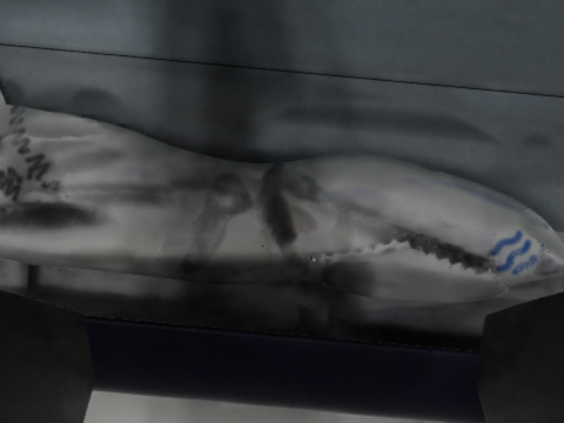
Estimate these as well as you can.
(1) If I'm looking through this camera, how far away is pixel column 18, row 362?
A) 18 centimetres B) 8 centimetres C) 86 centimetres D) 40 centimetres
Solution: B) 8 centimetres
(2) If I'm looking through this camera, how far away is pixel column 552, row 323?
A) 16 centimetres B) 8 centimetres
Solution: B) 8 centimetres
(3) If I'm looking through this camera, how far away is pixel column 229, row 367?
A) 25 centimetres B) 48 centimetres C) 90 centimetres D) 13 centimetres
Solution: D) 13 centimetres
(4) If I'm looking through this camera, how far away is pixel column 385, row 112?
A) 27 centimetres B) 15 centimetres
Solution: B) 15 centimetres
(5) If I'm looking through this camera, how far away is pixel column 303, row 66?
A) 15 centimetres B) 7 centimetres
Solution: A) 15 centimetres
